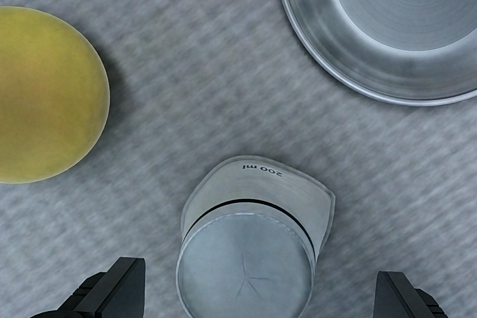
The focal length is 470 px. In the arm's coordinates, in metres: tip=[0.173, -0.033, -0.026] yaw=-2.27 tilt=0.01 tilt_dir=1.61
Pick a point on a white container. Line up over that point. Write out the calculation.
White container: pixel (251, 202)
Going straight down, the gripper lands at: (262, 262)
Offset right in the picture ≈ -0.005 m
Offset up in the picture ≈ 0.020 m
Picture right, in the arm's axes = (cos(yaw), sin(yaw)) = (cos(-2.27), sin(-2.27)) = (-0.644, -0.765)
Picture up, in the arm's axes = (-sin(yaw), cos(yaw)) = (0.765, -0.644)
Move = offset right × picture right + offset up × picture up = -0.005 × (-0.644, -0.765) + 0.020 × (0.765, -0.644) = (0.019, -0.009) m
Goal = tip + move = (0.173, -0.033) + (0.019, -0.009) = (0.192, -0.042) m
Distance to move = √(0.019² + (-0.009)²) = 0.021 m
Lined up already (within 0.02 m)? 0.021 ≥ 0.02, so no
